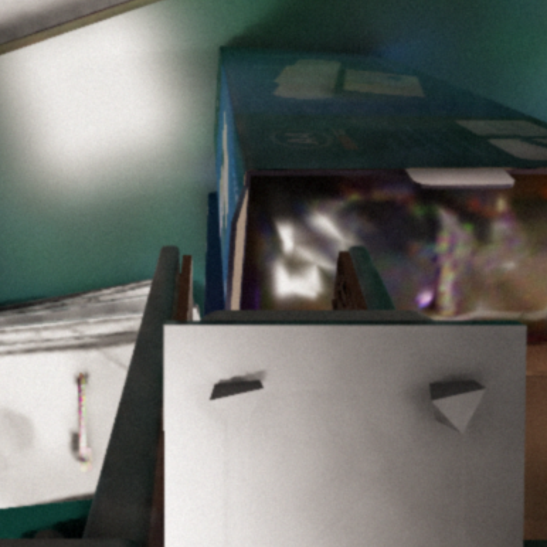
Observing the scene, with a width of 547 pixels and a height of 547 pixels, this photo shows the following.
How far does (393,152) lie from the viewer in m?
0.246

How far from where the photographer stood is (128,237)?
0.601 metres

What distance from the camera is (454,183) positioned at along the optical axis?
0.701ft

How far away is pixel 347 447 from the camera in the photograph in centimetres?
5.7

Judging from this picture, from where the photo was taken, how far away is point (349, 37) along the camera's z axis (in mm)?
556

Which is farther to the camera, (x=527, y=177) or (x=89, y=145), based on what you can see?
(x=89, y=145)

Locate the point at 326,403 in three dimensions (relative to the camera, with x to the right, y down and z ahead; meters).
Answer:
(0.004, 0.010, 0.057)

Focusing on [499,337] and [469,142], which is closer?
[499,337]

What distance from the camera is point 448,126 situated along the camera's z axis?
288 mm

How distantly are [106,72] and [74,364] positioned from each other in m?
0.227

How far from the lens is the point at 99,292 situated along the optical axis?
0.609 meters

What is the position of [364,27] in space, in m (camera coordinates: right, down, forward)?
(0.069, -0.185, 0.554)

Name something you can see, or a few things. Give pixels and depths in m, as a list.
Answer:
- pen (87, 455): 0.601 m

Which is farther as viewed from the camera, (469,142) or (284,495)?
(469,142)

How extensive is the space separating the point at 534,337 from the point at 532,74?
369 mm

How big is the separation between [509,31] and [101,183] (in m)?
0.336

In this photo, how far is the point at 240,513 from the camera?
5.7cm
